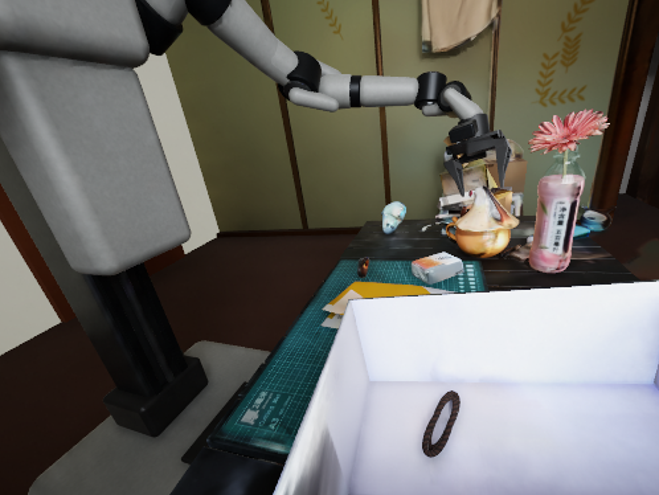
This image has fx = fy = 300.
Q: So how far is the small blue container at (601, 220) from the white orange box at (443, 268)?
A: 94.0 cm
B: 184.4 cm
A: B
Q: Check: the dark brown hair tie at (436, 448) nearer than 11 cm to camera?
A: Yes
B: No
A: B
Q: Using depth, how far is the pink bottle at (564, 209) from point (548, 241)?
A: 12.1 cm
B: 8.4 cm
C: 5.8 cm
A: C
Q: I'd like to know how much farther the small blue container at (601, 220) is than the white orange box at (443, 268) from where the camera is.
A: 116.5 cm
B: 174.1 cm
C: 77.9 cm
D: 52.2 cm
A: A
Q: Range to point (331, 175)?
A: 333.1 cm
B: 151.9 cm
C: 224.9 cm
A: C
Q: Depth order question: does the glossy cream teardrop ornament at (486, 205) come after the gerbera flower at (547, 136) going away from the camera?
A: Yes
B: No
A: A
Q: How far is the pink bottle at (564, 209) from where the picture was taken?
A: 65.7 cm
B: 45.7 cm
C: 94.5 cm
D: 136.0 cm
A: B
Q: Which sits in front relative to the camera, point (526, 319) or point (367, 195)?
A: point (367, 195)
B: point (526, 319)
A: B
